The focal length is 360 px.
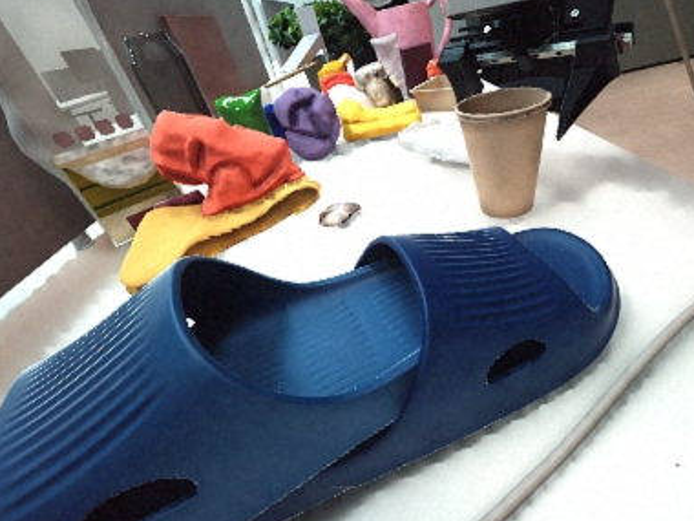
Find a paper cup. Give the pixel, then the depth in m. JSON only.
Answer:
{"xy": [506, 127], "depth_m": 0.267}

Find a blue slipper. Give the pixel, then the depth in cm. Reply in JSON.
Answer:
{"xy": [504, 315], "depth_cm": 16.9}

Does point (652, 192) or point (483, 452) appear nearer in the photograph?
point (483, 452)

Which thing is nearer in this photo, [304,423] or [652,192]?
[304,423]

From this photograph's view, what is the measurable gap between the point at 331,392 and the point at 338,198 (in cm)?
33.2

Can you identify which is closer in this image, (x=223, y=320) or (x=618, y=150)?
(x=223, y=320)

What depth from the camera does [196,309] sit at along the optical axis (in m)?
0.218

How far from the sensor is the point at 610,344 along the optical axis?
195mm

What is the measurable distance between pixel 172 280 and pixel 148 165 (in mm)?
421

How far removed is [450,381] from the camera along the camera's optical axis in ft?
0.526

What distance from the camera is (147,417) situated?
13.4 centimetres

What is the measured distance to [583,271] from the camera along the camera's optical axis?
213 millimetres

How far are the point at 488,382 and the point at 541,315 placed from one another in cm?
4.4

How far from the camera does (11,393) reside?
0.582ft

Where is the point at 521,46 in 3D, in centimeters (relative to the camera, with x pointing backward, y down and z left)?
(-29.1, -19.2, -15.7)

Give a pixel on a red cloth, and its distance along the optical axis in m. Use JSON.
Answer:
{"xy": [236, 154], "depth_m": 0.449}

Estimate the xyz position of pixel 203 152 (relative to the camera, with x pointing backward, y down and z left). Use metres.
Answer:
(-0.445, -0.127, 0.157)

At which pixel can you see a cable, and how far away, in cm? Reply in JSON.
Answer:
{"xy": [563, 446], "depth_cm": 15.8}

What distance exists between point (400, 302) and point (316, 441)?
85mm

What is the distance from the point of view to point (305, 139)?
598 millimetres

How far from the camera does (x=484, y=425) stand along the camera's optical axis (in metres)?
0.177
